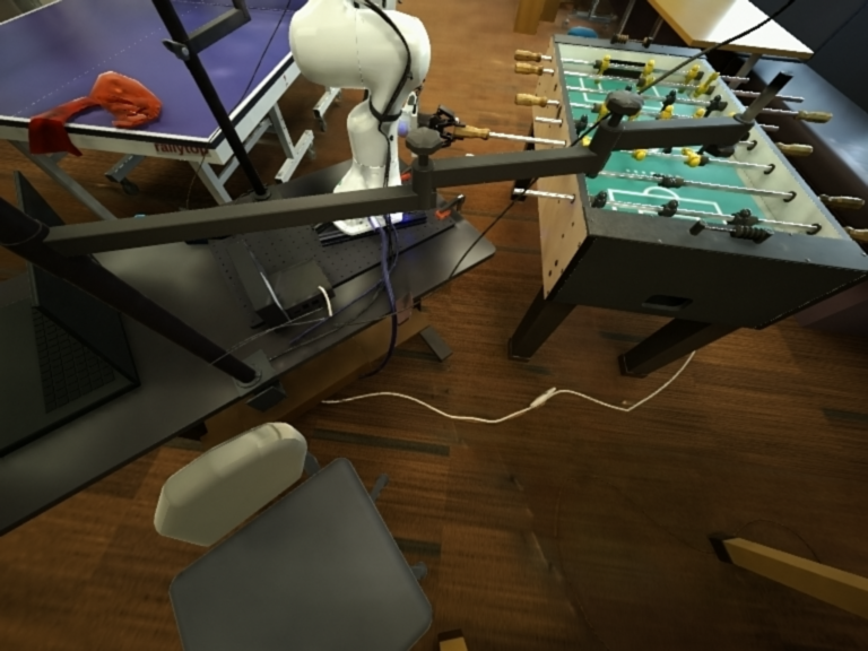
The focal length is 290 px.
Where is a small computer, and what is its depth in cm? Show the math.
Position in the image: (294, 289)
Opposite edges: (278, 297), (324, 275)
Size in the image = sqrt((324 - 278)^2 + (297 - 275)^2) = 51 px
True size: about 11.2 cm
Distance = focal length * true size / size in the image = 290 * 11.2 / 51 = 63.7 cm
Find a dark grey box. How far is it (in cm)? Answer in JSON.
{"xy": [250, 274], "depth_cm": 60.2}
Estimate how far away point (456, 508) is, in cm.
116.5
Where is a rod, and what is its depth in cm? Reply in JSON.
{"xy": [695, 162], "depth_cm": 97.8}
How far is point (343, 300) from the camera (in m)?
0.714
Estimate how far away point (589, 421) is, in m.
1.360
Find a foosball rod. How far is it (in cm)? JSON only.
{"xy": [644, 70], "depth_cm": 136.4}
